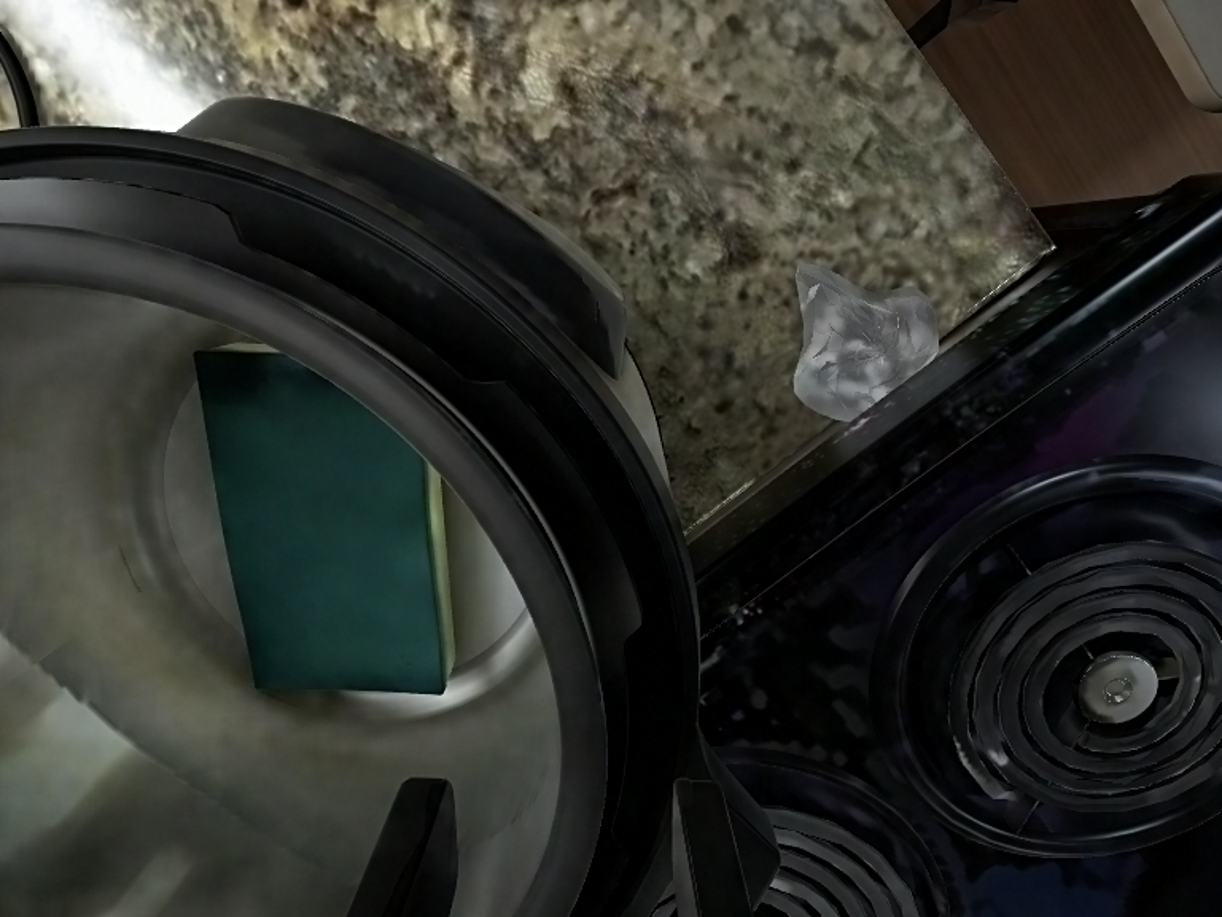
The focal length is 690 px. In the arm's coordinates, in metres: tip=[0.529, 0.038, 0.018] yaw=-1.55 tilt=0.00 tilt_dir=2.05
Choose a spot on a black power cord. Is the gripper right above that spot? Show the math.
Black power cord: at (29, 117)
Going straight down, the gripper lands at: (572, 729)
Offset right in the image ≈ -0.241 m
Offset up in the image ≈ 0.147 m
Image right, in the arm's axes = (cos(yaw), sin(yaw)) = (cos(-1.55), sin(-1.55)) = (0.021, -1.000)
Image up, in the arm's axes = (-sin(yaw), cos(yaw)) = (1.000, 0.021)
Move = offset right × image right + offset up × image up = -0.241 × (0.021, -1.000) + 0.147 × (1.000, 0.021) = (0.142, 0.244) m
Target = tip + move = (0.529, 0.038) + (0.142, 0.244) = (0.671, 0.282) m
Length of the move = √(0.142² + 0.244²) = 0.282 m
Lined up (within 0.02 m)? 0.282 ≥ 0.02, so no
